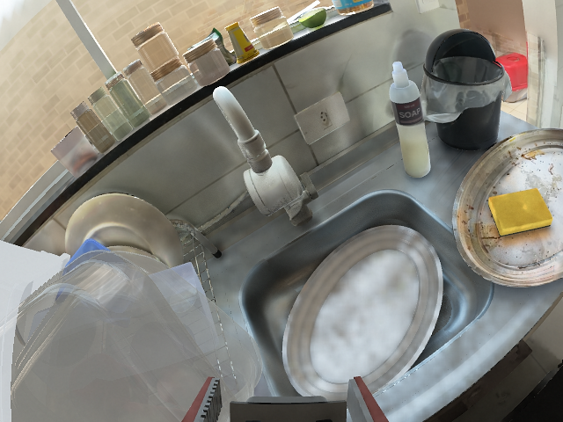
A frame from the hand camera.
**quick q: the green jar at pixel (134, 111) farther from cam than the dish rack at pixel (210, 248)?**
no

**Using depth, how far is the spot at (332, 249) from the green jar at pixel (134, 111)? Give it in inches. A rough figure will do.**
I'd say 21 in.

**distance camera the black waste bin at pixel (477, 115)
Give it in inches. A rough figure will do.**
20 in or so.

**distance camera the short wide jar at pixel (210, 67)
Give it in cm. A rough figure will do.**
Looks like 47 cm.

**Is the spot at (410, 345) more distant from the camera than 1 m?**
no

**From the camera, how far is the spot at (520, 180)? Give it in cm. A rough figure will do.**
Close to 46 cm.

